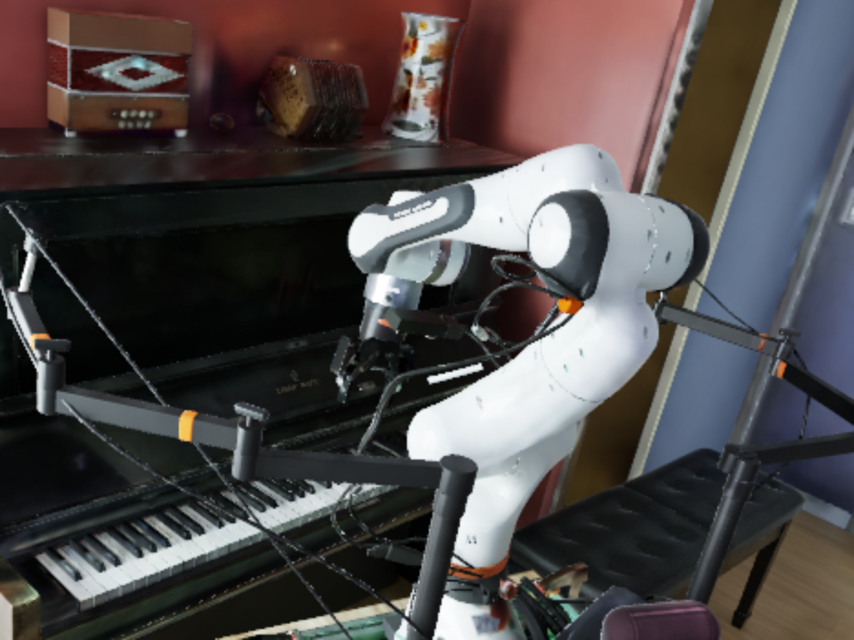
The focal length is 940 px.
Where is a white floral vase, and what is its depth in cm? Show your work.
Pixel: (409, 119)
Edge pixels: (396, 73), (452, 82)
Size in the image = sqrt((452 - 396)^2 + (82 - 73)^2) = 57 px
True size ≈ 13.6 cm
Distance from the camera = focal length * true size / size in the image = 940 * 13.6 / 57 = 224.3 cm
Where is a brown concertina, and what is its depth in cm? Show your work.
Pixel: (303, 95)
Edge pixels: (261, 96), (368, 104)
Size in the image = sqrt((368 - 261)^2 + (104 - 96)^2) = 107 px
True size ≈ 23.7 cm
Distance from the camera = focal length * true size / size in the image = 940 * 23.7 / 107 = 208.2 cm
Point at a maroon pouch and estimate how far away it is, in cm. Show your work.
Pixel: (624, 633)
Edge pixels: (600, 638), (720, 628)
Size in the image = sqrt((720 - 600)^2 + (638 - 628)^2) = 120 px
True size ≈ 14.6 cm
Distance from the camera = focal length * true size / size in the image = 940 * 14.6 / 120 = 114.4 cm
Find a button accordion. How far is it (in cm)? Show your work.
Pixel: (117, 88)
Edge pixels: (49, 71), (187, 75)
Size in the image = sqrt((187 - 49)^2 + (75 - 71)^2) = 138 px
True size ≈ 25.7 cm
Distance from the camera = focal length * true size / size in the image = 940 * 25.7 / 138 = 175.1 cm
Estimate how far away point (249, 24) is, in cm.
203.1
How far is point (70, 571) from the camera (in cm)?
147.0
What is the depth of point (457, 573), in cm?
129.6
